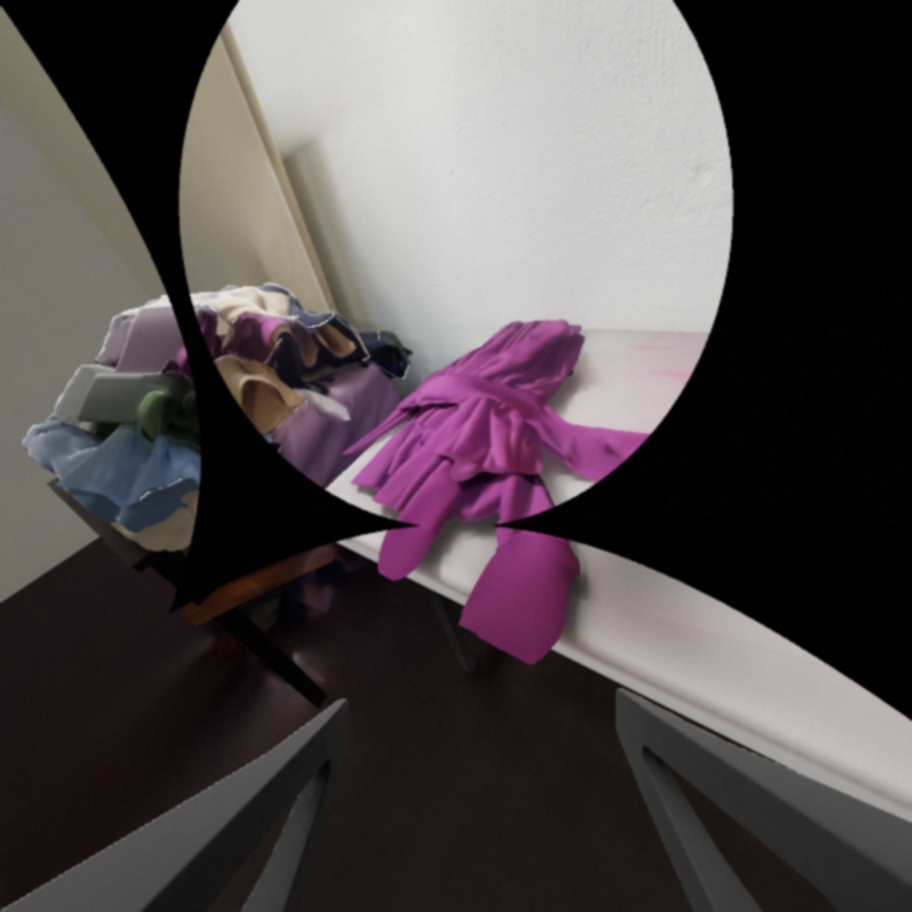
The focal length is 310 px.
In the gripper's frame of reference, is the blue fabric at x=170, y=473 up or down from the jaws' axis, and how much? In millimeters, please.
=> up by 64
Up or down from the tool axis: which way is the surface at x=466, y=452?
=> up
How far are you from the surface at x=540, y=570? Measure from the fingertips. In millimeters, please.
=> 143
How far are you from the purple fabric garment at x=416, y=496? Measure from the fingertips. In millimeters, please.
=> 219
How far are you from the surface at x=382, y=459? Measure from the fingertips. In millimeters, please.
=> 303
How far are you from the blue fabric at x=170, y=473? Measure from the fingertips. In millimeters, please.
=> 411
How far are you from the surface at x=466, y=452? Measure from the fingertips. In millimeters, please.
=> 236
